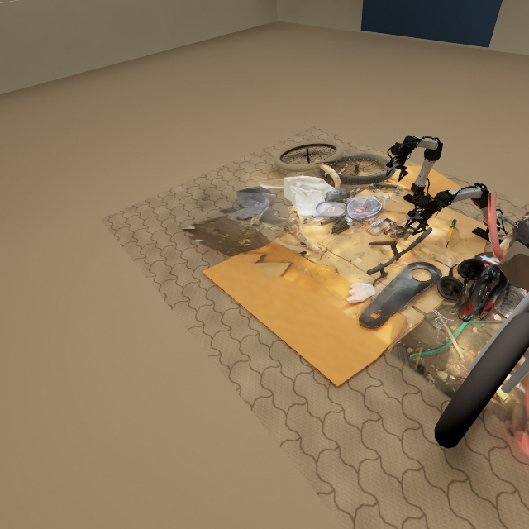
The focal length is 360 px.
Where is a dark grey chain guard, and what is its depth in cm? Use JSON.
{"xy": [383, 303], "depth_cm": 200.0}
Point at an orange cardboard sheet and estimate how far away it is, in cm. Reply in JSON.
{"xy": [325, 326], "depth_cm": 193.8}
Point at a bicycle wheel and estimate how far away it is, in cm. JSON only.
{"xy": [359, 156], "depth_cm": 321.6}
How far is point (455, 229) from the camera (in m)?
2.427
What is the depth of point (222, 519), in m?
1.357
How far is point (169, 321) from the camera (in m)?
2.100
